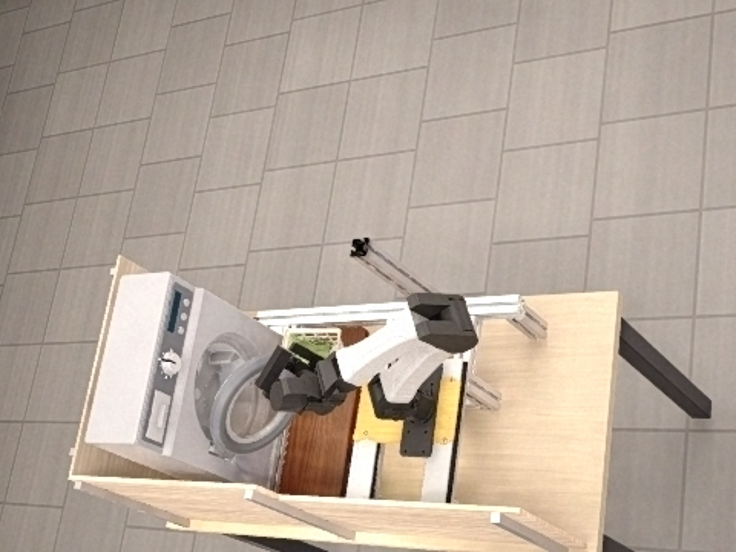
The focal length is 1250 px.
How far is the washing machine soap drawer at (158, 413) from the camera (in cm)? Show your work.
True size ≈ 9.8 cm
Edge pixels: (153, 439), (163, 392)
Apparent size = √((163 − 153)² + (439 − 392)²) = 48 px
Depth = focal length × true size ÷ apparent size = 1250 × 9.8 ÷ 48 = 255.2 cm
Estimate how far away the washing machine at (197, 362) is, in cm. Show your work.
True size ≈ 40.2 cm
Edge pixels: (172, 476), (212, 294)
Apparent size = √((212 − 172)² + (476 − 294)²) = 186 px
Depth = focal length × true size ÷ apparent size = 1250 × 40.2 ÷ 186 = 270.2 cm
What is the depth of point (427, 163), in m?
3.96
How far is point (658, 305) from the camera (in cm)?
332.2
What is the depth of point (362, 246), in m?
2.41
